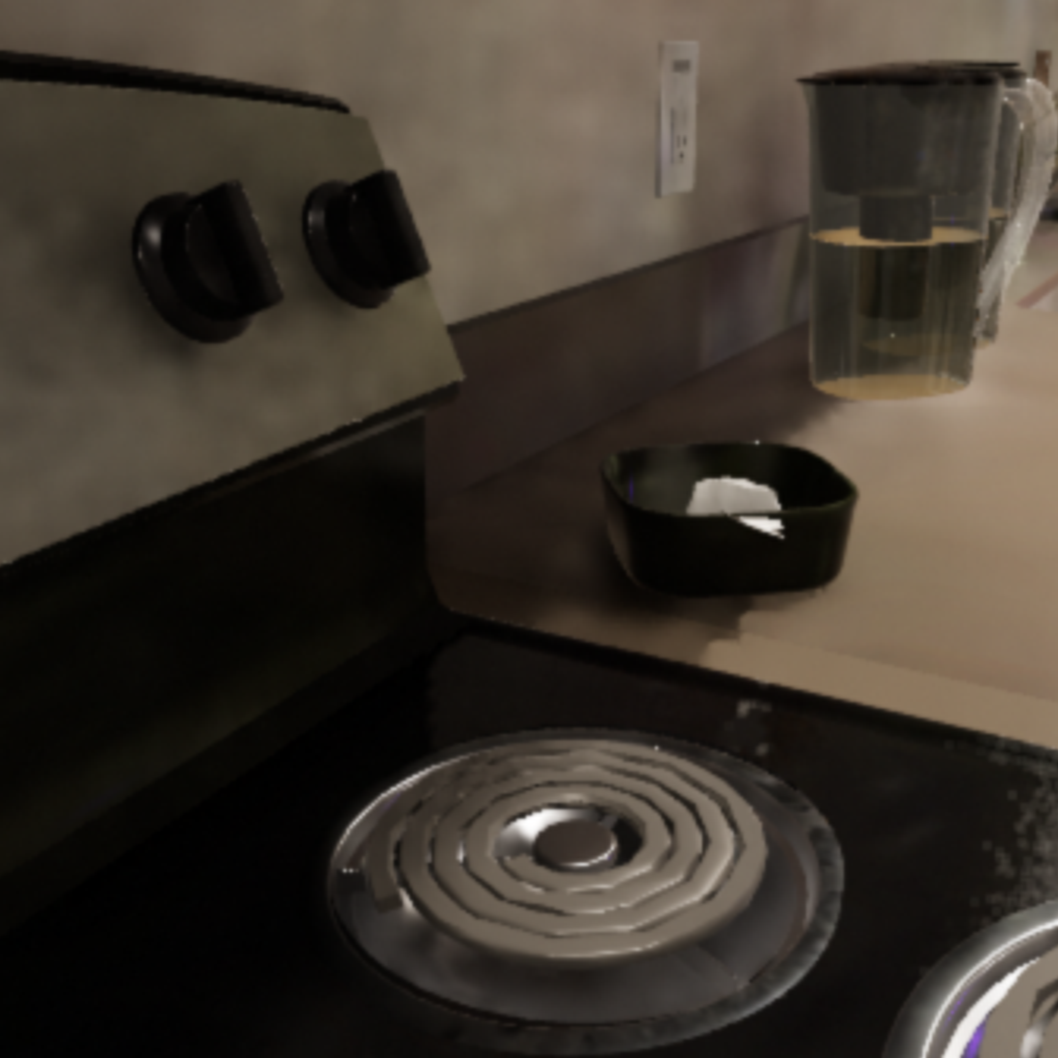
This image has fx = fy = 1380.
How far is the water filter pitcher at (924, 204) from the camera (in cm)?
110.7
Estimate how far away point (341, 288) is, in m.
0.572
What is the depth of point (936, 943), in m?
0.447
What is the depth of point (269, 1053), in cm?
39.6
